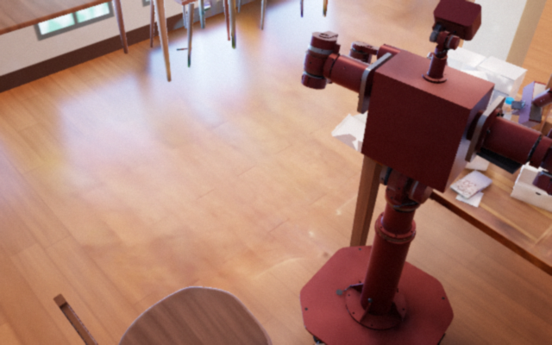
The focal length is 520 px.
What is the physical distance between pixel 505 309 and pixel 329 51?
5.195 feet

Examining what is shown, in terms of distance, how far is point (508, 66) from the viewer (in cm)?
219.4

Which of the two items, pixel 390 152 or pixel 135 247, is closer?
pixel 390 152

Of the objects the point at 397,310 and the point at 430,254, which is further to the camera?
the point at 430,254

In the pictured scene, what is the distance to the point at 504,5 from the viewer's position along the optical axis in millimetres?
3015

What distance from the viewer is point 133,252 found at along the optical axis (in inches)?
104.09

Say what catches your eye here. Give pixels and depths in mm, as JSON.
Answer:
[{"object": "patterned slab", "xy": [477, 181], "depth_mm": 1956}]

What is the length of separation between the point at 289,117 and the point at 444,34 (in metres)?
2.198

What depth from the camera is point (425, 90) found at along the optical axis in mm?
1396

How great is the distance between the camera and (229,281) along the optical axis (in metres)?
2.524

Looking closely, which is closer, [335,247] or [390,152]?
[390,152]

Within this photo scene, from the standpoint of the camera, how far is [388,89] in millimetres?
1468

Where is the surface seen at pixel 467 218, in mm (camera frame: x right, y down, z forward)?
(679, 163, 1856)

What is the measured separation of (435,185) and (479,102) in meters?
0.285

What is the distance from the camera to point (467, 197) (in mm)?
1888

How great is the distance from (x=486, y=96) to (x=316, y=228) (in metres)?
1.509

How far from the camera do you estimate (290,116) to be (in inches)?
139.42

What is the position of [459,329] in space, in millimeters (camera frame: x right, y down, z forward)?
(825, 704, 2360)
